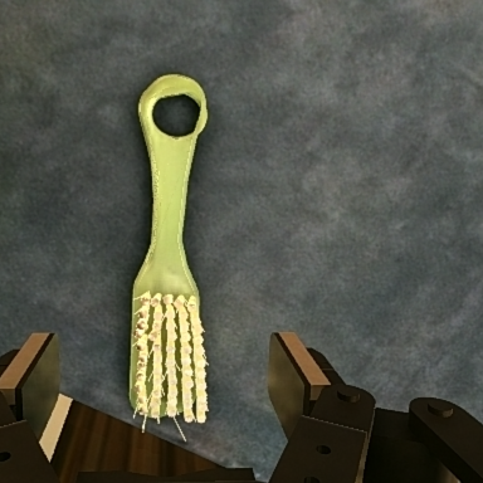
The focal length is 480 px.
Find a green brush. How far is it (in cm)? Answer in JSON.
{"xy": [176, 320], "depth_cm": 22.8}
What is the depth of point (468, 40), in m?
0.219
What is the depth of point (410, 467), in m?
0.103
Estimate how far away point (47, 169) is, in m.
0.217
